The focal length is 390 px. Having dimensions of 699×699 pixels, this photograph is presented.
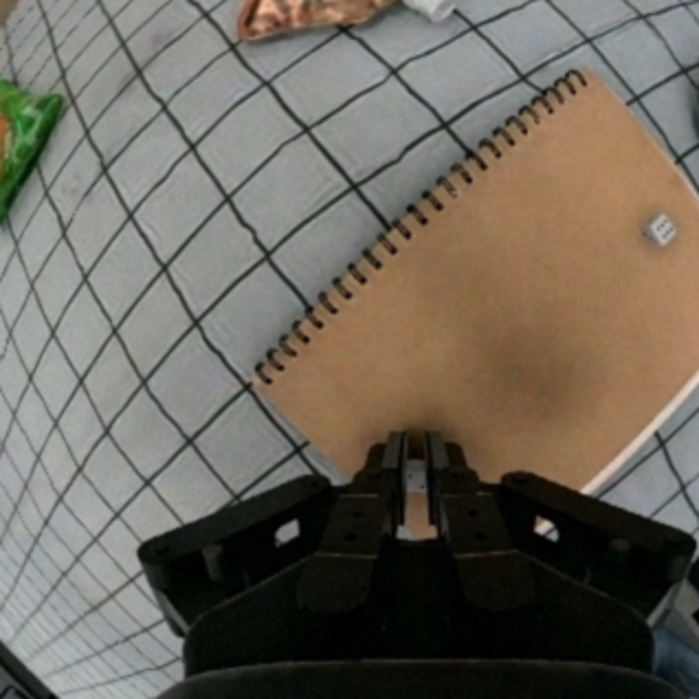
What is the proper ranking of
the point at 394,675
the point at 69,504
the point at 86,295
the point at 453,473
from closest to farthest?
the point at 394,675 → the point at 453,473 → the point at 86,295 → the point at 69,504

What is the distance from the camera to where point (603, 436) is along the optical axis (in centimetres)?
14.4

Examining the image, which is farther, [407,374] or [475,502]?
[407,374]

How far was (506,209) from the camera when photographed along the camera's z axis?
5.44 inches

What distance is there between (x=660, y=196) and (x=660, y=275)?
3.7 centimetres

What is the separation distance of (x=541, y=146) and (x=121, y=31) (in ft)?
0.857

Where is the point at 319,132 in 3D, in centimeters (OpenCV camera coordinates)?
(-1.7, -9.5, 15.6)

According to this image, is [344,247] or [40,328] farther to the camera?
[40,328]

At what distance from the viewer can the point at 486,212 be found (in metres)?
0.140

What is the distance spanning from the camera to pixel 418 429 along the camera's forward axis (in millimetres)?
158

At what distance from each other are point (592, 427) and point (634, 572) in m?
0.097

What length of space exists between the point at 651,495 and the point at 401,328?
0.161 m

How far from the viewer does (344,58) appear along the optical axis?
5.84 inches

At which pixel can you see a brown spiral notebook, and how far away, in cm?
(497, 315), 14.5 cm

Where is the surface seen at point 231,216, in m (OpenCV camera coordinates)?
(-0.056, -0.060, 0.168)

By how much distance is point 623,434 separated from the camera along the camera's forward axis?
0.467 feet

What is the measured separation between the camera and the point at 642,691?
0.017 m

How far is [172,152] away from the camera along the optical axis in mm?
169
